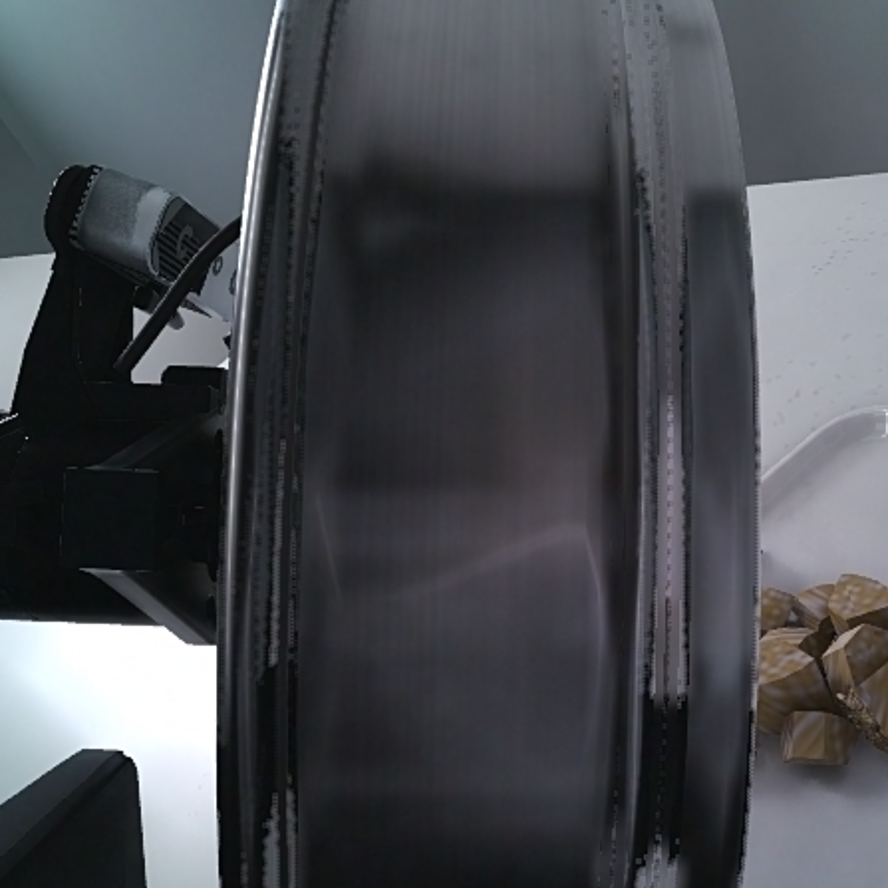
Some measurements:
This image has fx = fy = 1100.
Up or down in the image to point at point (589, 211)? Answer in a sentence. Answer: Move up in the image.
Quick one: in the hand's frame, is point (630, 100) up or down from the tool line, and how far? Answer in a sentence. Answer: You'd move 3.1 inches up.
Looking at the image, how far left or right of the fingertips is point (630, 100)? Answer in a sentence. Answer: My estimate is 0.3 inches right.
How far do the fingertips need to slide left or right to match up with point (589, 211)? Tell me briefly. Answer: Approximately 0.2 inches right.
